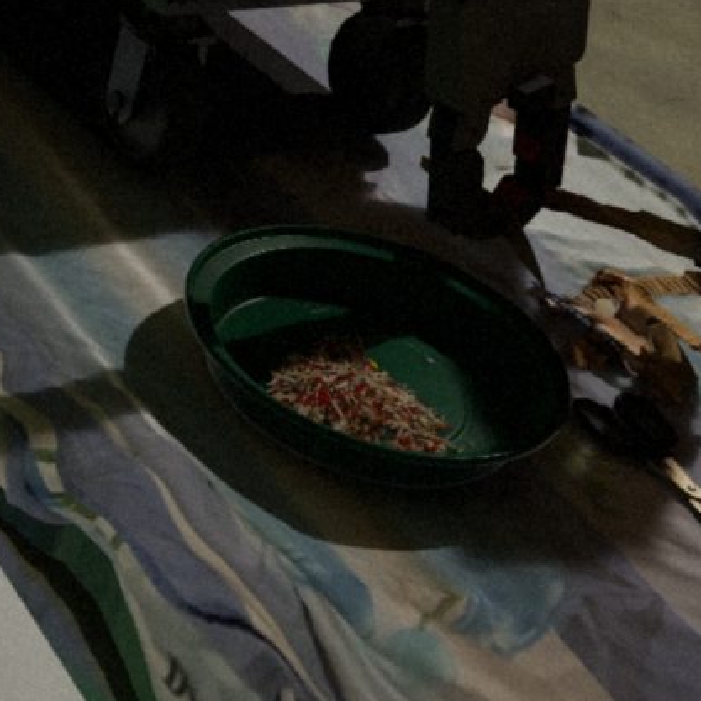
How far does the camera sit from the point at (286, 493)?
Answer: Roughly 1.65 m.
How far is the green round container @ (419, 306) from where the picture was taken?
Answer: It's 1.94 m away.
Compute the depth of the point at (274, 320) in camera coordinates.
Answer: 1.87 m from the camera.
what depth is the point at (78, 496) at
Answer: Roughly 1.55 m from the viewpoint.
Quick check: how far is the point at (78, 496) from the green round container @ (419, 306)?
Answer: Just about 0.50 m.
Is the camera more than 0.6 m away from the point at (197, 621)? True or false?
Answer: True.
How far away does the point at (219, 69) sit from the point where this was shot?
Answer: About 2.26 m from the camera.
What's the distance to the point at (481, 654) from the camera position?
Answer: Maybe 1.54 m.
